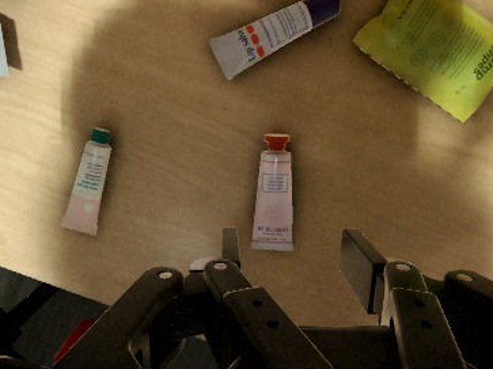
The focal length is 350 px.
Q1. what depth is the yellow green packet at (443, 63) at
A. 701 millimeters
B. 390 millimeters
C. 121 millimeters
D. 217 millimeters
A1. D

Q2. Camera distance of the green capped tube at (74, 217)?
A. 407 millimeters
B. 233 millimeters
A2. B

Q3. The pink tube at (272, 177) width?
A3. 23 millimeters

